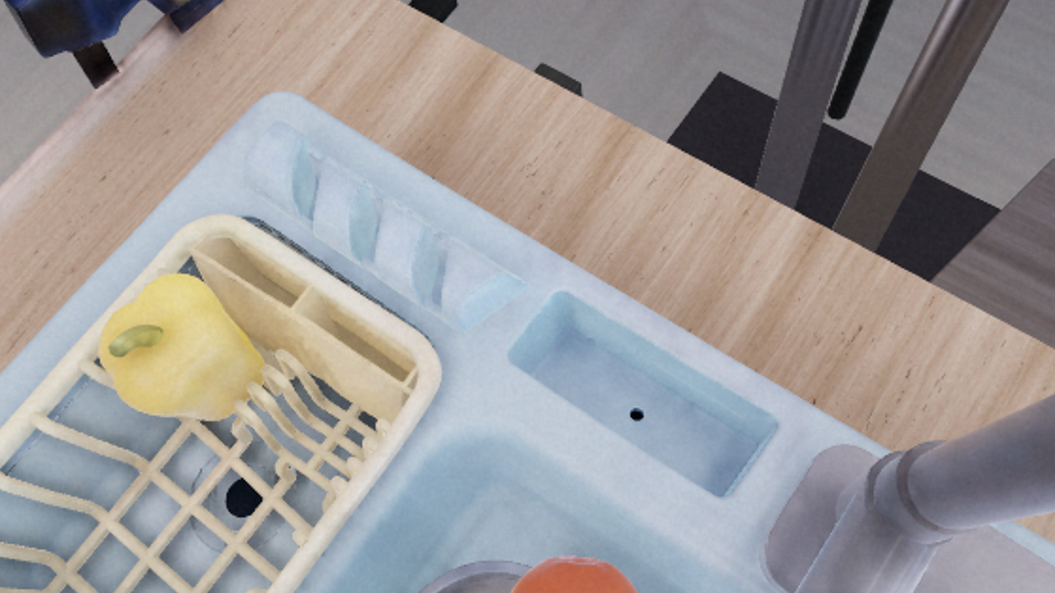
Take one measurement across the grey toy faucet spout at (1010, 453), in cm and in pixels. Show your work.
True size ≈ 2.1 cm
Edges: (1002, 417), (1024, 517)
Size in pixels = √((1024 − 1002)² + (517 − 417)²) = 102 px
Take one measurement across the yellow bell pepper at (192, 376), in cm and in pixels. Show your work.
True size ≈ 5.9 cm
Edges: (131, 302), (227, 417)
Size in pixels = √((227 − 131)² + (417 − 302)²) = 150 px
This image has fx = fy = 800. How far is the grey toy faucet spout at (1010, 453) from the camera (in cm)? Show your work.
Depth = focal length × true size / size in pixels = 800 × 2.1 / 102 = 16.5 cm
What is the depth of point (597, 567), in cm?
13.8
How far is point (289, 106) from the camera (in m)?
0.348
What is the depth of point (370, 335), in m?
0.320
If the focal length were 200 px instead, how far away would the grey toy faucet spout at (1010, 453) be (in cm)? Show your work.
Depth = focal length × true size / size in pixels = 200 × 2.1 / 102 = 4.1 cm
